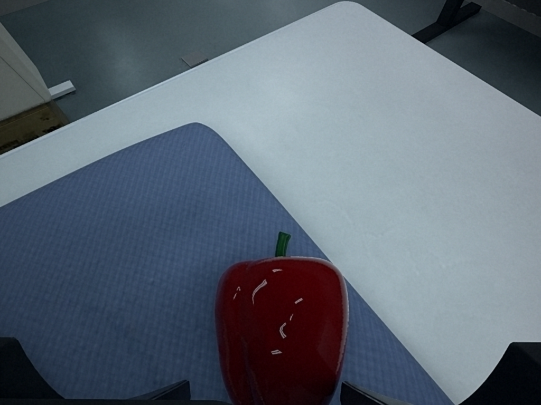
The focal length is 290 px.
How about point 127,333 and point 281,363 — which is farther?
point 127,333

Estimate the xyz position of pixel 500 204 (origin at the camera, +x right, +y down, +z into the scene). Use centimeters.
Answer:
(23.7, 0.2, 29.4)

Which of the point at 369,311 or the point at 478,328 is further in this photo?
the point at 478,328

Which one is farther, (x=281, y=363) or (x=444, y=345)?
(x=444, y=345)

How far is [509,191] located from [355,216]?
0.550ft

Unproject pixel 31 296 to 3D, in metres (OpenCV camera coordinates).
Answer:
(-0.174, 0.068, 0.208)

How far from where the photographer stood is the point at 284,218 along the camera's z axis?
0.796 ft

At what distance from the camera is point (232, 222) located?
235 millimetres

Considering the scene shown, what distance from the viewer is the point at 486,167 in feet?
1.037

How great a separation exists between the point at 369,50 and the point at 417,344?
386 millimetres

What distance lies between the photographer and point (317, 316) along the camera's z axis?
136 millimetres

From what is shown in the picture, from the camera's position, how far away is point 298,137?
0.338 meters

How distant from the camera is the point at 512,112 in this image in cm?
35.6

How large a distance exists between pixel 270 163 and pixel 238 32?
1.656 metres

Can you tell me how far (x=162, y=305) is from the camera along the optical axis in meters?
0.204

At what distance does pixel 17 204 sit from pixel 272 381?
261 millimetres

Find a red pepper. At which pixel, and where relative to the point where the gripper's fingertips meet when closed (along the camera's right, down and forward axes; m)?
(292, 309), offset (0.013, -0.041, -0.006)

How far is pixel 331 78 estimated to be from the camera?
388mm
